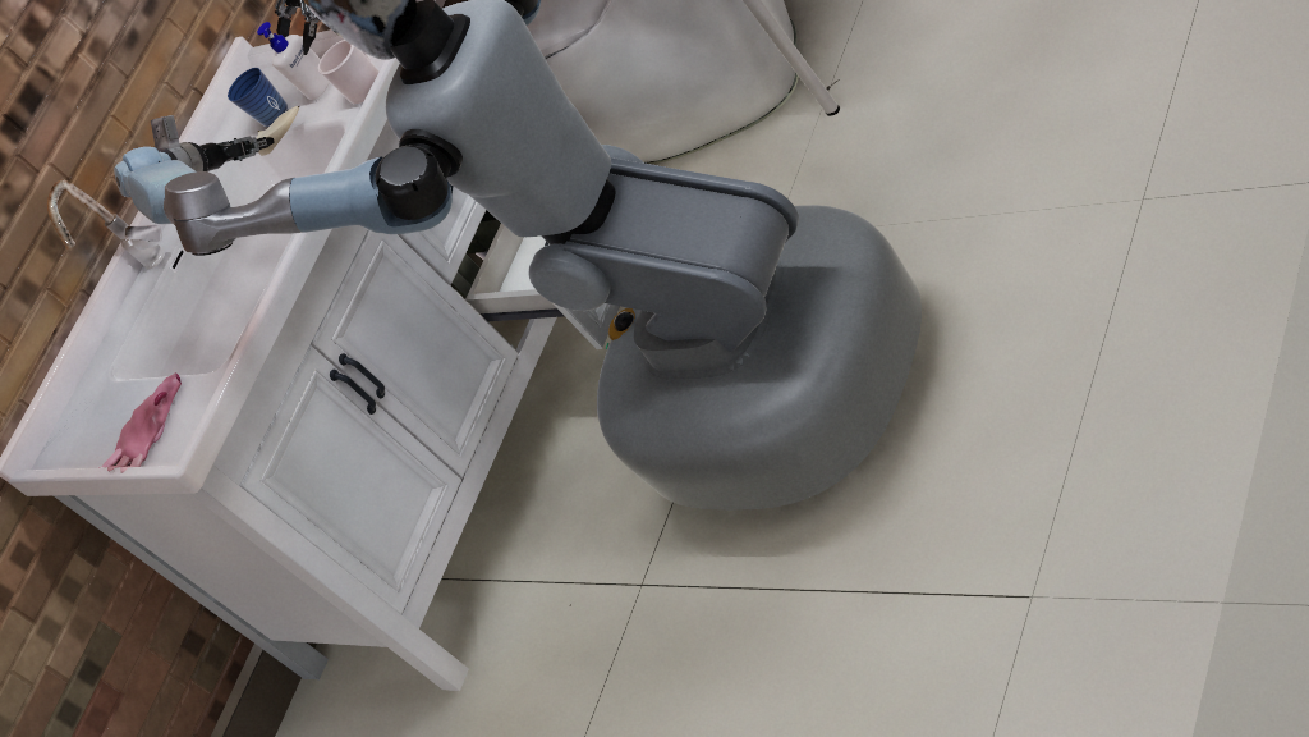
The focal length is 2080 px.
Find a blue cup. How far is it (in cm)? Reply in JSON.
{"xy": [258, 92], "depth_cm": 392.2}
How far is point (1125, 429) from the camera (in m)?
3.415
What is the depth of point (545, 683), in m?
3.818
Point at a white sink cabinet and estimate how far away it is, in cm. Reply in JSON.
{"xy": [193, 315], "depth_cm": 392.4}
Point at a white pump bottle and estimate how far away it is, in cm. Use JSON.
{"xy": [301, 67], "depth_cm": 389.3}
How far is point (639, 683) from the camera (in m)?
3.687
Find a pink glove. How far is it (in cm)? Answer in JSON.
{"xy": [148, 427], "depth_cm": 355.2}
